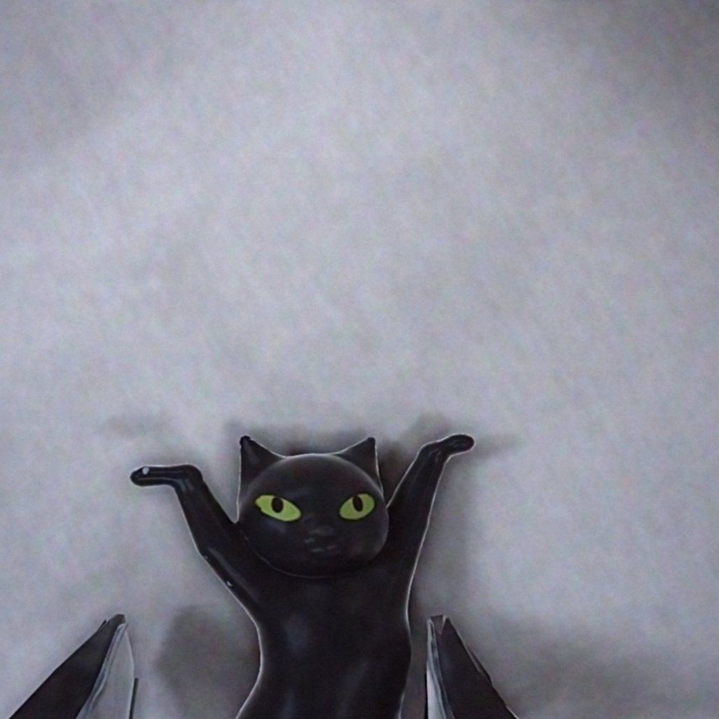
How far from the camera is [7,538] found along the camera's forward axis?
110 millimetres

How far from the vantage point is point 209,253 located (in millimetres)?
110

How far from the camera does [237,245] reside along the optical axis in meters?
0.110

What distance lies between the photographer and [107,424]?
0.361ft

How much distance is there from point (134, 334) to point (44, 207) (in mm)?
21

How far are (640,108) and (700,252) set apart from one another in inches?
0.85

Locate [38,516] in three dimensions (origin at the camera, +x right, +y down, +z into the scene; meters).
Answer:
(-0.044, 0.022, 0.110)

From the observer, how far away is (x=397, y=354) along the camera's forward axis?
0.360 ft

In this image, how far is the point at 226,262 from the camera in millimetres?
110

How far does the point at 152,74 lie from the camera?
0.110 m

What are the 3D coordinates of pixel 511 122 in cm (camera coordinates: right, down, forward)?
(2.1, -3.3, 11.0)

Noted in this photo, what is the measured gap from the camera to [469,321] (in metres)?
0.110

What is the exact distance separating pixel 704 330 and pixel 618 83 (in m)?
0.036

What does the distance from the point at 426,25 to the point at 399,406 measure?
0.052 m

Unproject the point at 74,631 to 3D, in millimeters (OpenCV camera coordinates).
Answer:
(-39, 37, 110)

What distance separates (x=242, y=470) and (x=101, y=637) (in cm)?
2.6

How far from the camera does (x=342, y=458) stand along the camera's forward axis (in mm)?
102

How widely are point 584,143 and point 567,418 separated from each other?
38 mm
